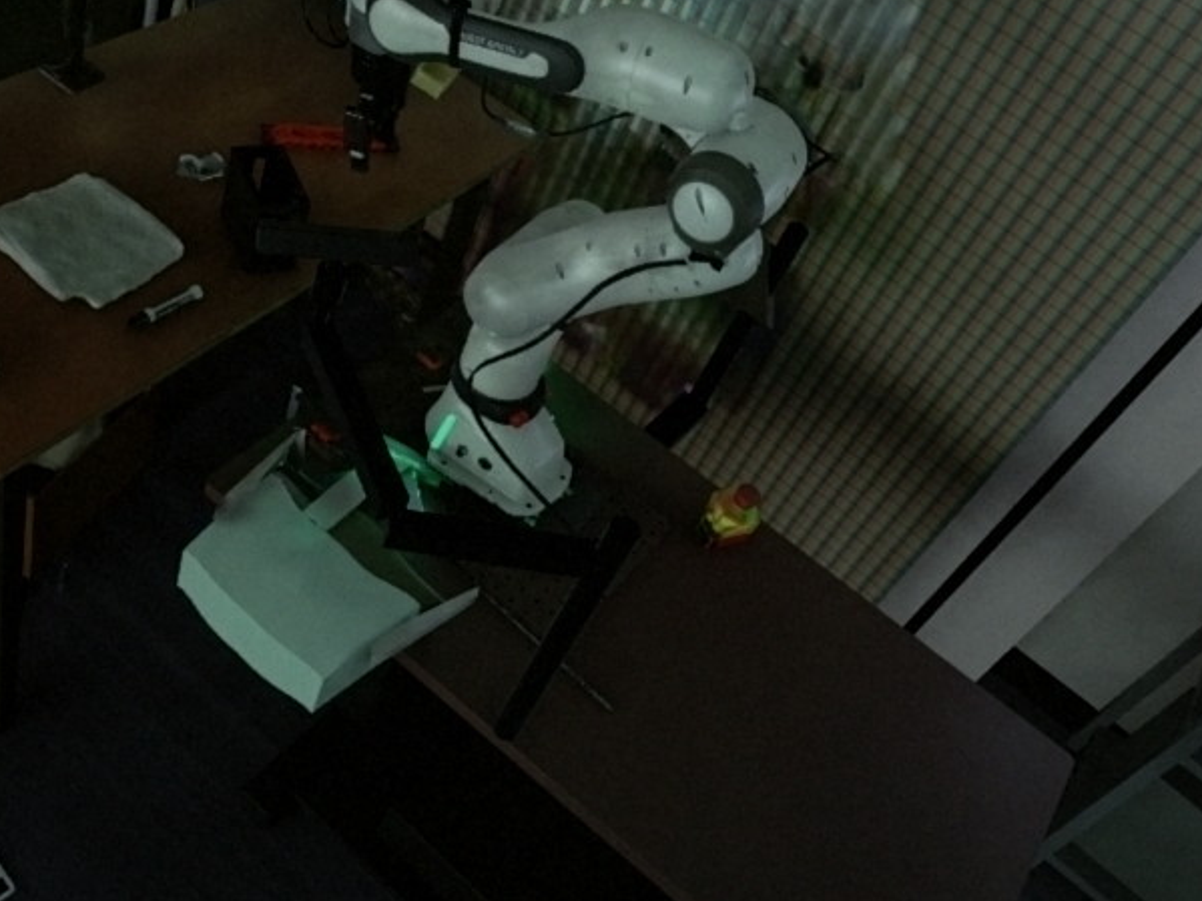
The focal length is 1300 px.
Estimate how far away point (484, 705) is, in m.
1.627
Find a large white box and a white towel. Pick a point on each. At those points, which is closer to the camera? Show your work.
Large white box: pixel (291, 556), depth ≈ 156.7 cm
White towel: pixel (65, 225), depth ≈ 184.5 cm
Depths: 156.7 < 184.5
Answer: large white box
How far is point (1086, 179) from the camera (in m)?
2.074
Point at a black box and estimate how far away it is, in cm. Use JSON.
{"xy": [237, 183], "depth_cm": 188.1}
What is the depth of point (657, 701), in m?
1.708
